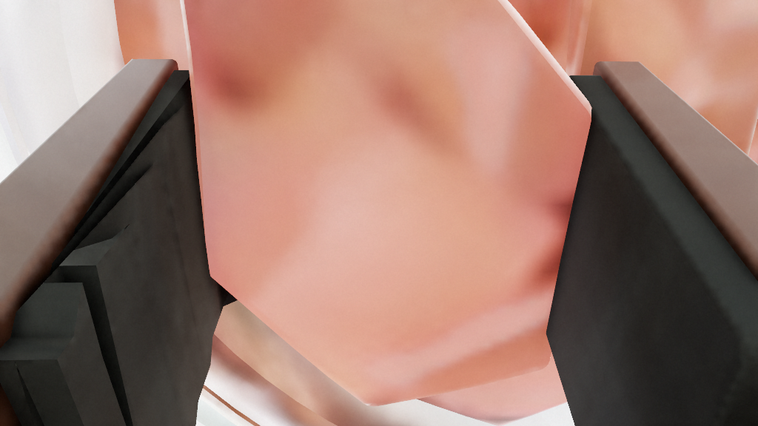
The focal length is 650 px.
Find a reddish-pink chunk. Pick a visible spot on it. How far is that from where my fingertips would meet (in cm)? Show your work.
Where the fingertips would meet: pixel (385, 186), depth ≈ 6.7 cm
Reddish-pink chunk: pixel (392, 253), depth ≈ 6.2 cm
Ahead = object depth − fingertip depth = 6.2 − 6.7 = -0.5 cm
Right of the fingertips ≈ 0.1 cm
Down from the fingertips ≈ 0.7 cm
Total distance = √(ahead² + right² + down²) = √((-0.5)² + 0.1² + 0.7²) = 0.9 cm
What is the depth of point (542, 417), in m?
0.131
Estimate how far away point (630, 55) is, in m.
0.082
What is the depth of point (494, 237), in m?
0.060
